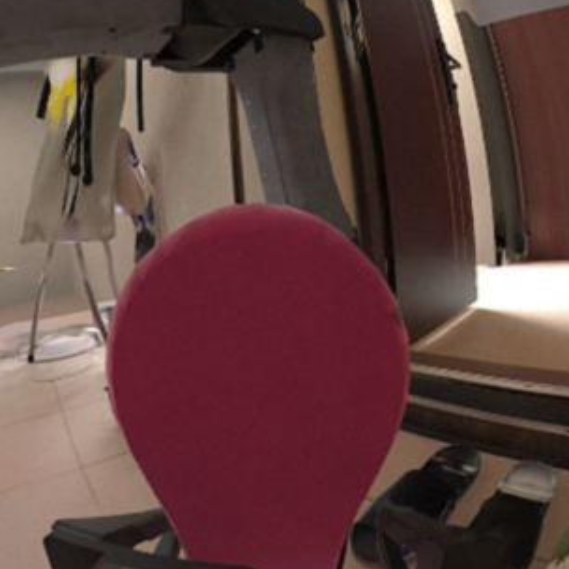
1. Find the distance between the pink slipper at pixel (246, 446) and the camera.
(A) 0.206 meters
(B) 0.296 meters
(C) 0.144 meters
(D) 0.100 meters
(D)
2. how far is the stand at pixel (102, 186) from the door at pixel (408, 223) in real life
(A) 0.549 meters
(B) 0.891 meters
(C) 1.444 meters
(B)
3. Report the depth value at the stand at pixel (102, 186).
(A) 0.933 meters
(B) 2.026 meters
(A)
